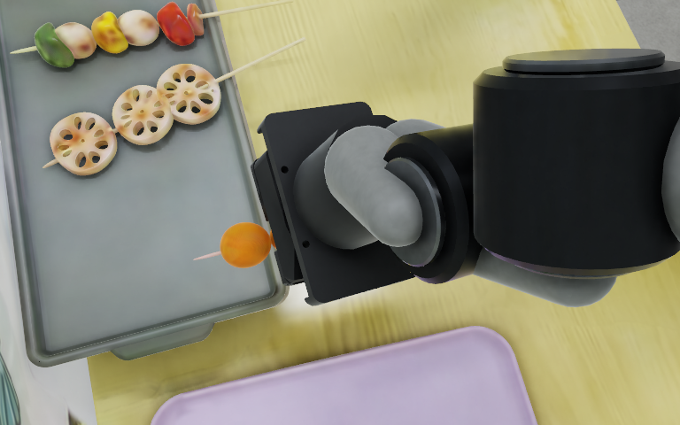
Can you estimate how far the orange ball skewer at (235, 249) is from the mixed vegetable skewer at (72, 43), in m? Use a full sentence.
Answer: From the mixed vegetable skewer at (72, 43) to the orange ball skewer at (235, 249) it is 0.280 m.
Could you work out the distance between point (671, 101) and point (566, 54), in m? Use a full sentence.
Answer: From point (671, 101) to point (566, 54) it is 0.037 m.
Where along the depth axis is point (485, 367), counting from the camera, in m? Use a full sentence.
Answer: The depth at point (485, 367) is 0.574 m.
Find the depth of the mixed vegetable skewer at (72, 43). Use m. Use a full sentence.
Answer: The distance between the lens and the mixed vegetable skewer at (72, 43) is 0.569 m.
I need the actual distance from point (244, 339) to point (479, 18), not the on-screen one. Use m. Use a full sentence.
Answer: The Euclidean distance from point (244, 339) to point (479, 18) measures 0.413 m.
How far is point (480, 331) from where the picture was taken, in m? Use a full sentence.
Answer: Point (480, 331) appears at a camera distance of 0.579 m.
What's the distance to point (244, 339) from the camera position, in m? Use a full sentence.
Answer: The camera's distance to point (244, 339) comes out to 0.575 m.
